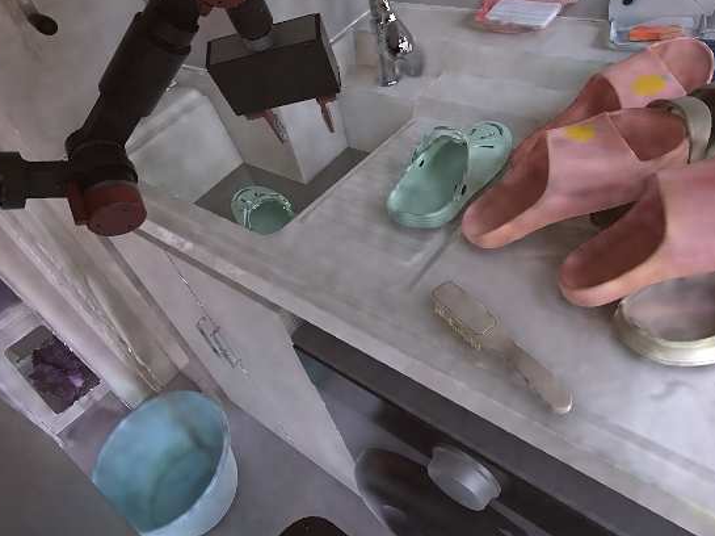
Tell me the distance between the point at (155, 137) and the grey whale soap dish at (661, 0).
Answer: Approximately 90.8 centimeters.
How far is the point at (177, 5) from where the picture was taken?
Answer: Approximately 50.8 centimeters.
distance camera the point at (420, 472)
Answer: Approximately 80.0 centimeters.
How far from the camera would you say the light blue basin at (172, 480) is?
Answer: Approximately 163.9 centimeters.
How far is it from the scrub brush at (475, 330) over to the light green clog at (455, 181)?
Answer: Approximately 28.1 centimeters.
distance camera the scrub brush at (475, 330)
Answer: Approximately 57.0 centimeters.
